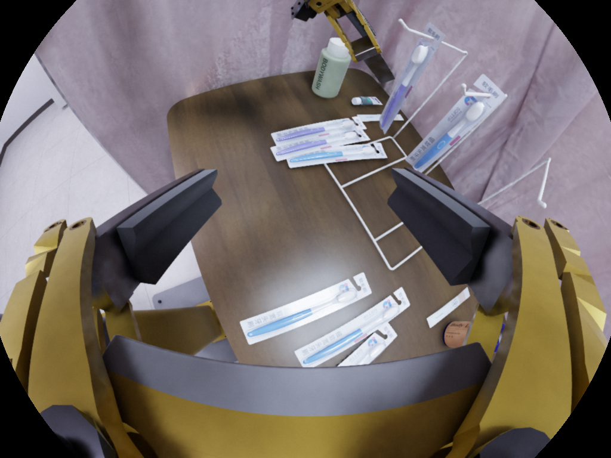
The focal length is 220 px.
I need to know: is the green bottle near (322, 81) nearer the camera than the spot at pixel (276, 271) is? no
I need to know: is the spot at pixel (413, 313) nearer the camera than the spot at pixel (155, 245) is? no
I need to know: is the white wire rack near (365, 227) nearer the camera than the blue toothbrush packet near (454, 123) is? no
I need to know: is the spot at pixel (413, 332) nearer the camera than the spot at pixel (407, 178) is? no
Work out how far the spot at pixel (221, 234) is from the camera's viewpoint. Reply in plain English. Somewhere near 359 mm.
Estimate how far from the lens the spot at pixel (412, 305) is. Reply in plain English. 374 mm.
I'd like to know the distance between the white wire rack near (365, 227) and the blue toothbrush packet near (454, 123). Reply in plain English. Close to 239 mm.
